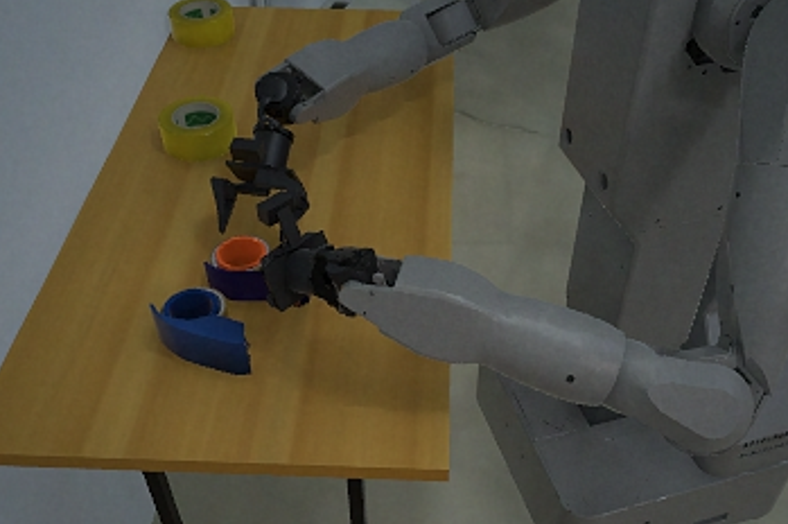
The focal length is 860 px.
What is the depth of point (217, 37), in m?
1.769
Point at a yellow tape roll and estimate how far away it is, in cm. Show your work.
Pixel: (193, 123)
Endpoints: (160, 135), (234, 122)
Apparent size = sqrt((234 - 160)^2 + (135 - 122)^2) = 75 px
Actual size: about 12.6 cm
Distance = focal length * actual size / apparent size = 860 * 12.6 / 75 = 144.5 cm
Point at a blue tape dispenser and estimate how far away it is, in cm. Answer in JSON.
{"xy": [197, 310], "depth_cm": 119.9}
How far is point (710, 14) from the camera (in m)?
1.014
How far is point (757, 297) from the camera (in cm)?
96.2
